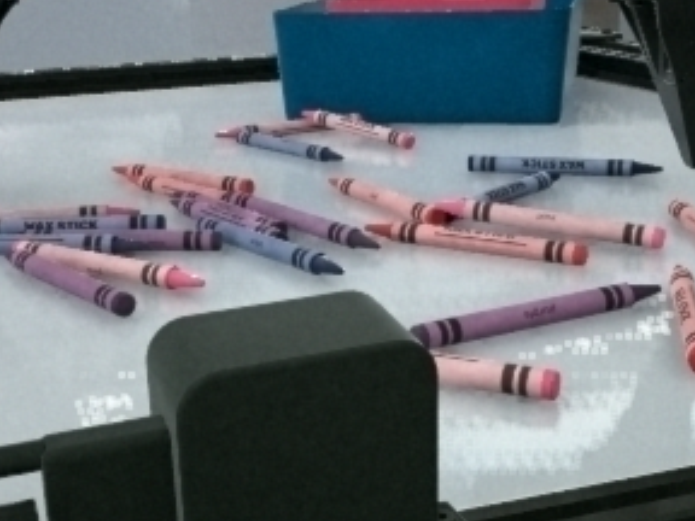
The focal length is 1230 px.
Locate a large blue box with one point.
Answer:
(437,56)

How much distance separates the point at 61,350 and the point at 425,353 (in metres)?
0.186

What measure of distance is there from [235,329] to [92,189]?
0.395m

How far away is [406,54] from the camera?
0.738 m

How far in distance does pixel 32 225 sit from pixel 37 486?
0.238m

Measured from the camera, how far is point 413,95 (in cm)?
74.6

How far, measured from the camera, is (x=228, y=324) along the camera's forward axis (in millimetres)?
219

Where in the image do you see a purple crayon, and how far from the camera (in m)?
(184, 237), 0.473 m

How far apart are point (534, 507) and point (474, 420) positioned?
0.049 metres

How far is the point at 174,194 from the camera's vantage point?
0.556 m

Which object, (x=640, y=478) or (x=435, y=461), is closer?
(x=435, y=461)

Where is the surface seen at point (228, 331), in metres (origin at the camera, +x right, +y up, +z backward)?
(-0.021, -0.013, -0.216)

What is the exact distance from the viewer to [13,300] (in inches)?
16.57

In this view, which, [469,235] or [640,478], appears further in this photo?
[469,235]

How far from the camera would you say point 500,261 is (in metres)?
0.450

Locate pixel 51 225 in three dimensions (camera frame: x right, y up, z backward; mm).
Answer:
(-121, 14, -501)

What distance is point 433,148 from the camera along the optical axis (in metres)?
0.675

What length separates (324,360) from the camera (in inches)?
8.12

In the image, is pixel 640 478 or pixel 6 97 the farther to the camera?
pixel 6 97
